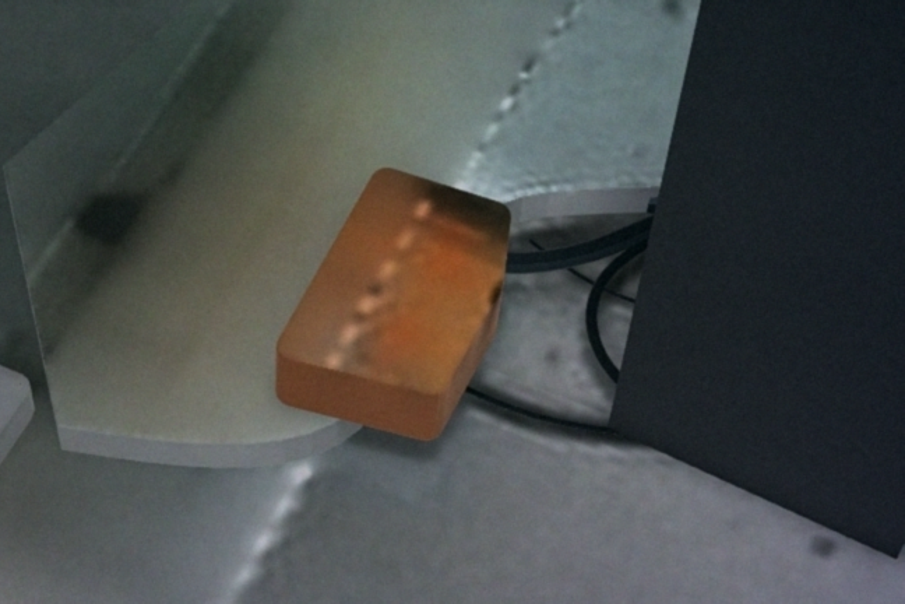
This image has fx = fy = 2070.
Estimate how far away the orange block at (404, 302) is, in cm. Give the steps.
Real size ≈ 12.2 cm
Endpoints: (341, 419), (466, 191)
Size in pixels = √((466 - 341)² + (419 - 191)²) = 260 px
Depth = focal length × real size / size in pixels = 2070 × 12.2 / 260 = 97.1 cm
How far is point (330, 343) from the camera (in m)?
0.896
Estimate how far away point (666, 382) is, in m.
0.899
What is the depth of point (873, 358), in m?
0.820
